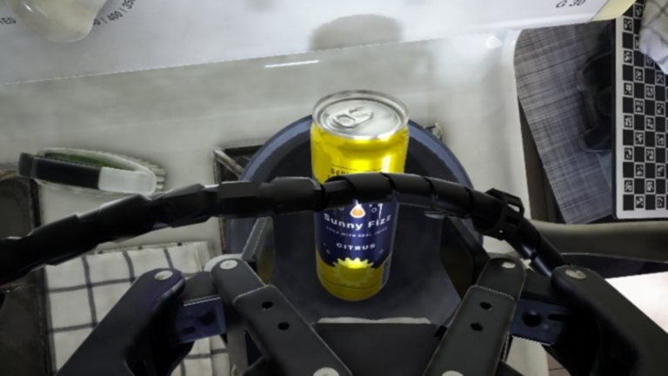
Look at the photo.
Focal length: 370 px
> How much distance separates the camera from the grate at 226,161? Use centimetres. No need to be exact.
roughly 32 centimeters
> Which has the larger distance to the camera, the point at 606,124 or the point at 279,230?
the point at 606,124
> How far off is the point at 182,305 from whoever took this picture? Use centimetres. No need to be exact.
roughly 11 centimeters
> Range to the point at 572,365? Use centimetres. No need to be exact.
roughly 11 centimeters
